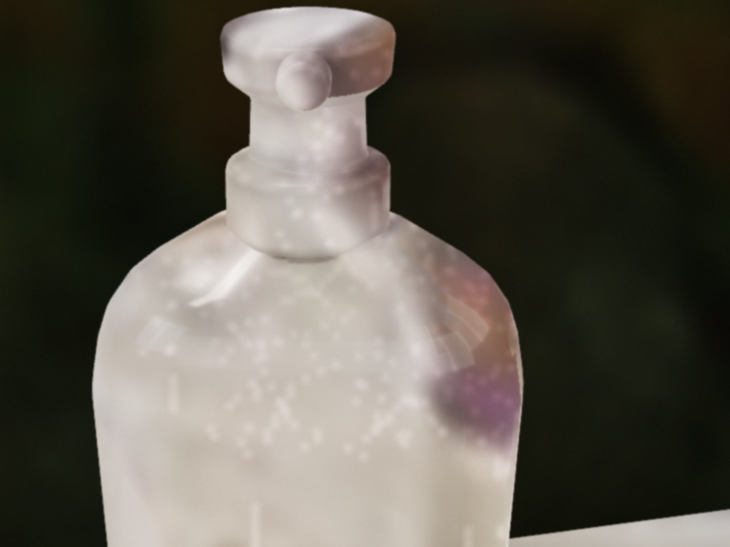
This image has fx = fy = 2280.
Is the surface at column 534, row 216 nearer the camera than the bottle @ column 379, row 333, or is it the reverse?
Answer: The bottle @ column 379, row 333.
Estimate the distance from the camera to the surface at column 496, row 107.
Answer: 598 millimetres.
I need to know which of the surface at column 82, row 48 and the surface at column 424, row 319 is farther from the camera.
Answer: The surface at column 82, row 48.
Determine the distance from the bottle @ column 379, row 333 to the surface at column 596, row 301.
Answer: 168 millimetres.
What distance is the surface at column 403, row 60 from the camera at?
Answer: 586 millimetres.
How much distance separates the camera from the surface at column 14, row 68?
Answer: 558 millimetres.
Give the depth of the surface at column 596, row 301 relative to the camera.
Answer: 626 millimetres.
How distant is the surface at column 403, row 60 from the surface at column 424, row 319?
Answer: 131 millimetres.
